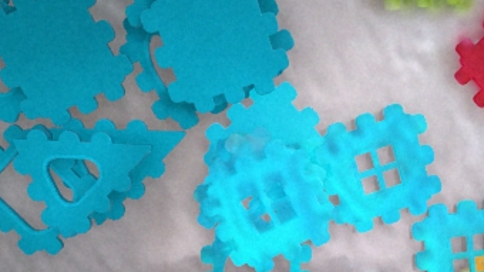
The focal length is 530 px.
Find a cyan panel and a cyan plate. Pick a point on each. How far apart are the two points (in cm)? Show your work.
Cyan panel: at (241, 148), depth ≈ 24.6 cm
Cyan plate: at (64, 30), depth ≈ 22.8 cm
Difference in the image plane ≈ 8.9 cm
Depth difference = 24.6 - 22.8 = 1.8 cm
Total distance = √(difference in the image plane² + depth difference²) = √(8.9² + 1.8²) = 9.1 cm
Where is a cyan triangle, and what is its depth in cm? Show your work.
Position in the image: (120, 164)
Edge pixels: (79, 233), (83, 141)
Span in the image = √((83 - 79)² + (233 - 141)²) = 92 px
Actual span ≈ 4.4 cm
Depth = focal length · actual span / span in the image = 530 · 4.4 / 92 = 25.3 cm
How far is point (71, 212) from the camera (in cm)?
24.9
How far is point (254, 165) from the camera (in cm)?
24.4
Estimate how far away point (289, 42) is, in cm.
23.4
